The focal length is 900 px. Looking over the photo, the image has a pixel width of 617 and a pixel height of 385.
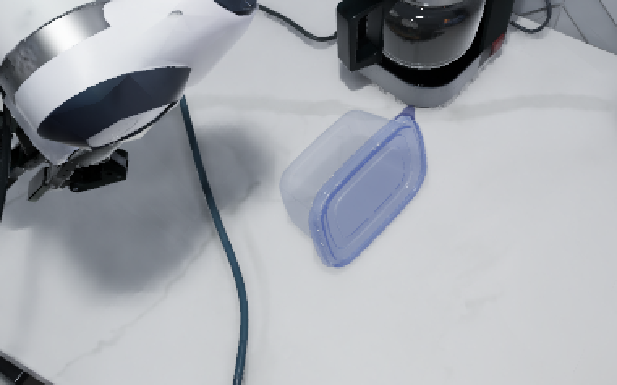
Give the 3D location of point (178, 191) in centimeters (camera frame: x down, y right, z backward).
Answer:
(-0.1, -13.7, -94.8)

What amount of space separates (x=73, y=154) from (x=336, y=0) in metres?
0.511

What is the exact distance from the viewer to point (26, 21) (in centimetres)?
54.6

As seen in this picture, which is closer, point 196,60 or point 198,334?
point 196,60

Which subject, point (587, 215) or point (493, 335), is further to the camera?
point (587, 215)

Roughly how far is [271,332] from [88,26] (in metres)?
0.404

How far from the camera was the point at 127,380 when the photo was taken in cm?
84.4

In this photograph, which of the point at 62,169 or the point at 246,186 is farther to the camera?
the point at 246,186

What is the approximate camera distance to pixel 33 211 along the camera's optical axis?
3.087 feet

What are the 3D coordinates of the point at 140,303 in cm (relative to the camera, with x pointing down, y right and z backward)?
(10.9, -16.5, -88.4)

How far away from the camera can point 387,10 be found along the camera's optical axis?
2.957ft

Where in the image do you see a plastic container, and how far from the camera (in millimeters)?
[373,167], 859 millimeters

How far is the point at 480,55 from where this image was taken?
978 millimetres

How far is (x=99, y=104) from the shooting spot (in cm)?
55.4

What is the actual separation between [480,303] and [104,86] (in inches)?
18.46

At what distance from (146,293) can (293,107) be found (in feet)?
0.875

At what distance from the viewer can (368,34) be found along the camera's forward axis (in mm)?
955

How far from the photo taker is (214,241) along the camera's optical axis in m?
0.916
